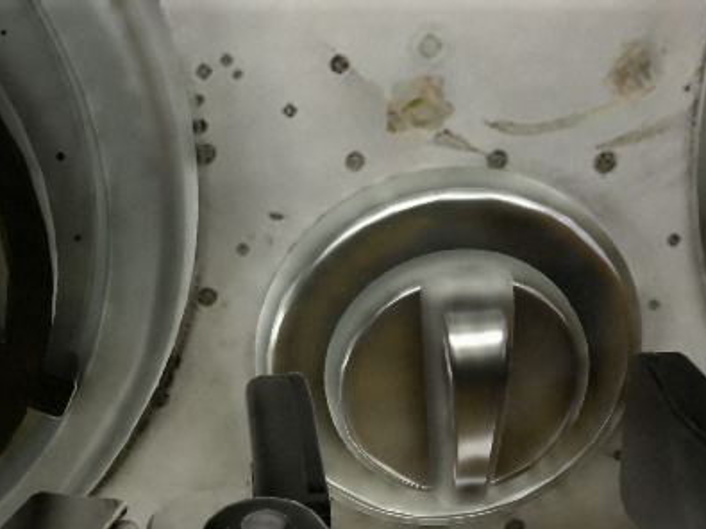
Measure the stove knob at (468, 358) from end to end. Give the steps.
Physical size ≈ 3.5 cm
Edges: (363, 464), (549, 279)
Apparent size = √((549 - 363)² + (464 - 279)²) = 262 px
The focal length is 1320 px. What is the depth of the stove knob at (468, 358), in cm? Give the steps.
Distance = focal length · physical size / apparent size = 1320 · 3.5 / 262 = 17.6 cm
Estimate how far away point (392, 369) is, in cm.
17.4
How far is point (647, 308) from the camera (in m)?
0.184
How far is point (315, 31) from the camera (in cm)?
16.6
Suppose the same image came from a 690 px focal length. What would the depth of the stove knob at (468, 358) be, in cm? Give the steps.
Distance = focal length · physical size / apparent size = 690 · 3.5 / 262 = 9.2 cm
